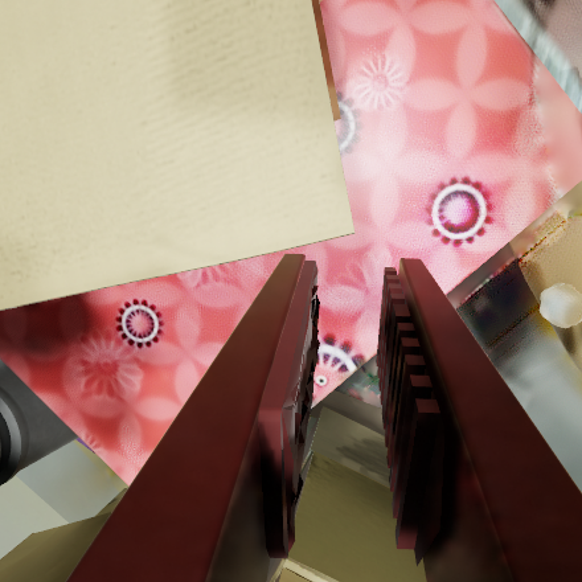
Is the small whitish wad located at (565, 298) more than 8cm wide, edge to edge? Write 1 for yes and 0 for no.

0

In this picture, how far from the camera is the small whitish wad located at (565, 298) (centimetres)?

45.4cm

